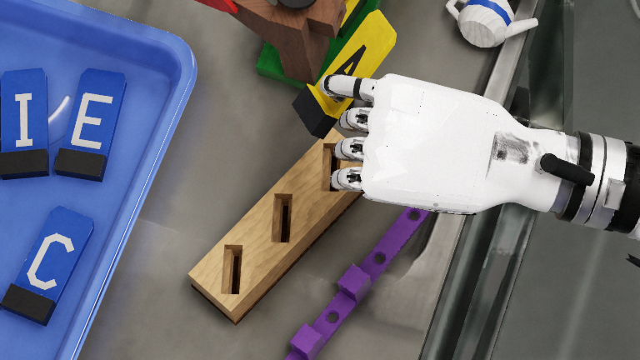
* **d(the teapot at column 477, row 28, point column 587, row 221):** 0.30 meters
* **distance from point column 452, row 258 to the purple bar at column 302, row 345:** 0.13 meters
* **the purple bar at column 302, row 345 camera distance:** 1.68 meters
